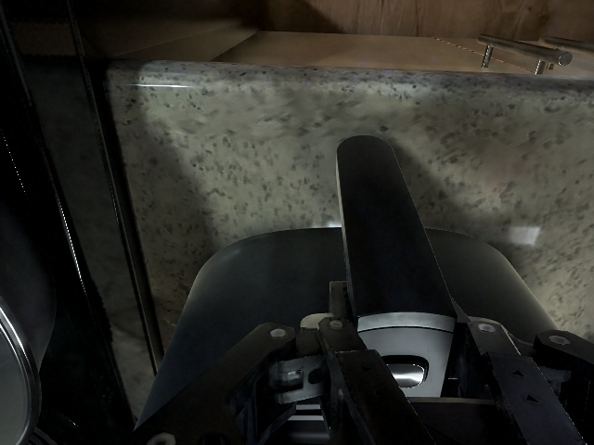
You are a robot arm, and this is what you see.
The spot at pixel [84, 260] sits 8.6 in from the camera.
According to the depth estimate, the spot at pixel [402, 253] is 5.6 in from the camera.
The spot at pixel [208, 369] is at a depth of 3.8 in.
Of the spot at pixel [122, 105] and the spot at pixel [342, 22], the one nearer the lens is the spot at pixel [122, 105].
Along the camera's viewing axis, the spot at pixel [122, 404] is 11.1 in out.
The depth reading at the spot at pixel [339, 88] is 8.8 in.
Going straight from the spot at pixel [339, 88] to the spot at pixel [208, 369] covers 7.1 in.
